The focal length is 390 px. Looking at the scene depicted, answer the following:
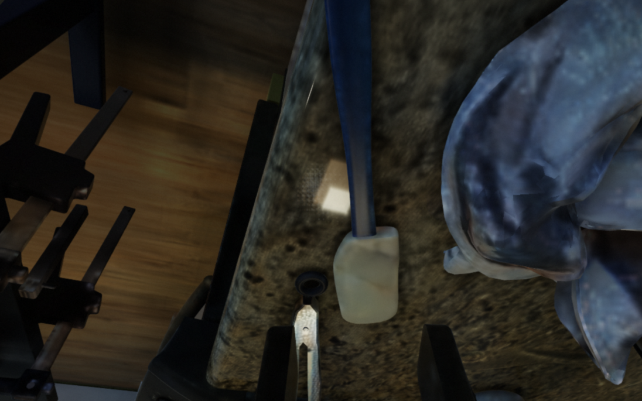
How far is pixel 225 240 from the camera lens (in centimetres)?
55.9

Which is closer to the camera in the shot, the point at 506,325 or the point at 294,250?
the point at 294,250

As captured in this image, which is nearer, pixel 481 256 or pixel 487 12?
pixel 487 12

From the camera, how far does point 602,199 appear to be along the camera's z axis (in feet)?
0.50

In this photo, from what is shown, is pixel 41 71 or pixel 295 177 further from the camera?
pixel 41 71

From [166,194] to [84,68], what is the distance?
501mm

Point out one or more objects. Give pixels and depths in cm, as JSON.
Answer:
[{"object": "silicone scraper", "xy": [374, 291], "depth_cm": 26.4}]

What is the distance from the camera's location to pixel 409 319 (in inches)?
12.11

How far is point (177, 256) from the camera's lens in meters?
1.60

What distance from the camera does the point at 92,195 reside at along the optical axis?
1.38m

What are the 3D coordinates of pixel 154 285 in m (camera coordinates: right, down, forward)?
(-0.727, 0.373, 1.733)

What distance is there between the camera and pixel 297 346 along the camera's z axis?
292mm

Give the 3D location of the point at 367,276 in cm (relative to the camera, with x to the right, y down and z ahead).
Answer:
(3.0, 5.0, 25.1)

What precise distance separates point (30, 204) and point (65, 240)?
9.2cm

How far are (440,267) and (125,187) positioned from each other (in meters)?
1.32

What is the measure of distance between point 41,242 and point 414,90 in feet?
5.83

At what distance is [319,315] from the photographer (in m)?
0.30

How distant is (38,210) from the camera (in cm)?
33.2
